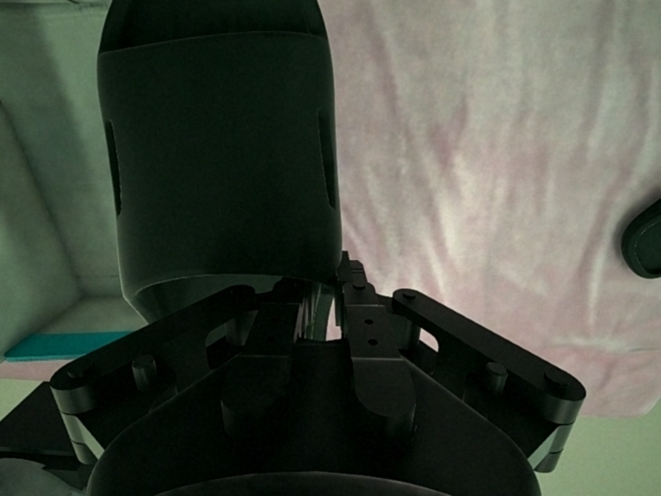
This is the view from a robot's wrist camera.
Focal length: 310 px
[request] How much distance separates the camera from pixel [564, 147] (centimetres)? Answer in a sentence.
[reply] Pixel [564, 147] lies at roughly 30.3 cm from the camera.
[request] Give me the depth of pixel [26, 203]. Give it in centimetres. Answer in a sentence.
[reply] From the viewpoint of this photo, pixel [26, 203] is 29.1 cm away.
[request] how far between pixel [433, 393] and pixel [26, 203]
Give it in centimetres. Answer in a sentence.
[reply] The Euclidean distance from pixel [433, 393] to pixel [26, 203] measures 39.0 cm.
